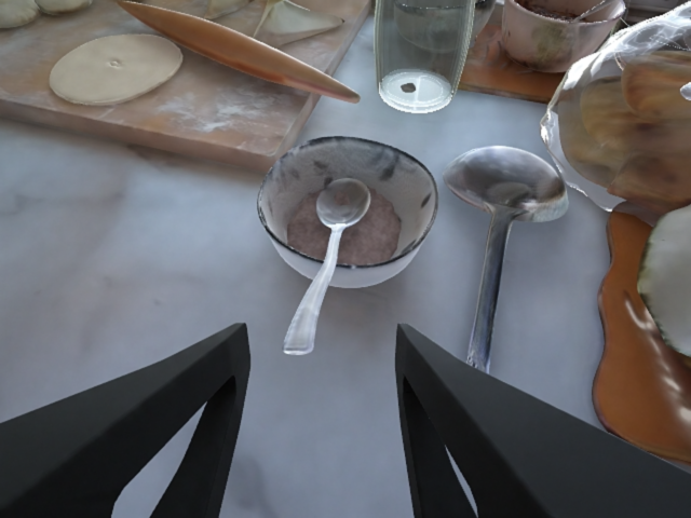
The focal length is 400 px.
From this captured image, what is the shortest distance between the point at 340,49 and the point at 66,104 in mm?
270

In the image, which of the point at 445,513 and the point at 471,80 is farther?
the point at 471,80

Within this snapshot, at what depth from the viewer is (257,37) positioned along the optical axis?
0.411 meters

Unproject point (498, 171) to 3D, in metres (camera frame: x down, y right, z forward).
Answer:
(-0.064, 0.112, 0.295)

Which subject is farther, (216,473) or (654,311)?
(654,311)

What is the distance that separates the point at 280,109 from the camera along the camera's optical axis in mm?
363

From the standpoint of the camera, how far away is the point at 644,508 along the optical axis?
34mm

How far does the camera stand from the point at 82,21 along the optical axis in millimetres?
460

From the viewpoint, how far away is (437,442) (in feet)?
0.291

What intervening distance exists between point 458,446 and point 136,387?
4.8 centimetres

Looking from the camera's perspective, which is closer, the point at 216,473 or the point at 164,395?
the point at 164,395

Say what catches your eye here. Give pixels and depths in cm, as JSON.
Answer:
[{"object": "metal ladle", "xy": [484, 173], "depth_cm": 29.7}, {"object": "triangular dough pastry", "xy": [286, 23], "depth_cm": 43.0}, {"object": "white leaf patterned bowl", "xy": [416, 212], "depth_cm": 28.6}, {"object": "silver metal spoon", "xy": [311, 300], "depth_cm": 17.7}, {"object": "wooden rolling pin", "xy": [213, 41], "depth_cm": 38.3}, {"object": "pale dough wrapper", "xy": [138, 57], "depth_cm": 40.8}]

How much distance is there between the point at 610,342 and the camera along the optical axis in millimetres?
249

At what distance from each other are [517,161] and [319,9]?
0.326 m

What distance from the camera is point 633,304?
0.264m

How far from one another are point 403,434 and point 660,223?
259mm

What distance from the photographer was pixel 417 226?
0.920 ft

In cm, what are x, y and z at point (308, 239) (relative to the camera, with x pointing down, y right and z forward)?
(-1.4, -2.6, 27.8)
